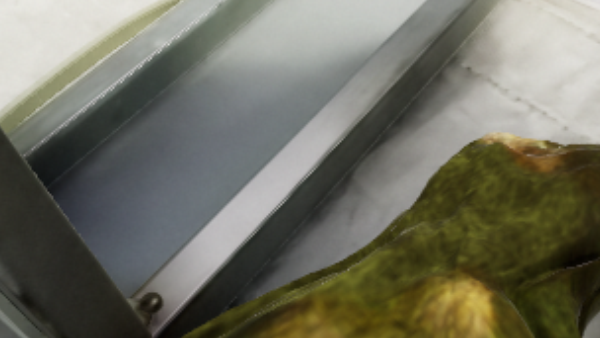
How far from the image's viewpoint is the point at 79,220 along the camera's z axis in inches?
11.47

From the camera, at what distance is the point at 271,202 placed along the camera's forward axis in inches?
9.95

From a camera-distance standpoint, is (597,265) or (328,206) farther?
(328,206)

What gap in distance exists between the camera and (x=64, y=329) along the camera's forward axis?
0.635ft

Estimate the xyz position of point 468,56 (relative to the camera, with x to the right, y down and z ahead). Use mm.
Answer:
(81, -54, 316)

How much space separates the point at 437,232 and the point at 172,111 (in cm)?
16.3

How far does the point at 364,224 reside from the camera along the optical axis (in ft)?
0.868

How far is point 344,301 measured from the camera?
7.56 inches

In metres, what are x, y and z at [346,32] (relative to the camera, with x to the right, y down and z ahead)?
(0.024, -0.068, 0.339)

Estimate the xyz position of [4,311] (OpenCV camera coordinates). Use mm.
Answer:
(-74, 36, 183)

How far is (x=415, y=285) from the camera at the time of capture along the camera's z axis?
187 mm

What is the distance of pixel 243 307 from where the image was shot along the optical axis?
0.217 m

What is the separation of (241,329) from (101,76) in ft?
0.530

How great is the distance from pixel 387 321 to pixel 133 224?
138 mm

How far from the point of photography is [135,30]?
1.195 feet

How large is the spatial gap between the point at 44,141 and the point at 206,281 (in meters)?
0.107

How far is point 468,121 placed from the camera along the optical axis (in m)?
0.289

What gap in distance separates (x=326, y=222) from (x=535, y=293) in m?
0.103

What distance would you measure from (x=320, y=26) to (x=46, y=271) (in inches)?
8.11
